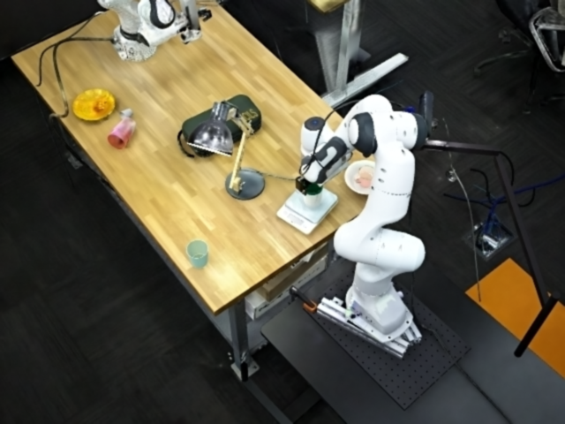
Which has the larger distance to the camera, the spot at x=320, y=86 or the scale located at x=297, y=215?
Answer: The spot at x=320, y=86 is the more distant one.
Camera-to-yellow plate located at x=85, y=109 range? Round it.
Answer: 10 feet.
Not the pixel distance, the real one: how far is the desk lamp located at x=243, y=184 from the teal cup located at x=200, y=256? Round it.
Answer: 1 foot or so.
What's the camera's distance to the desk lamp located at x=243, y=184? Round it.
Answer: Depth: 9 feet.
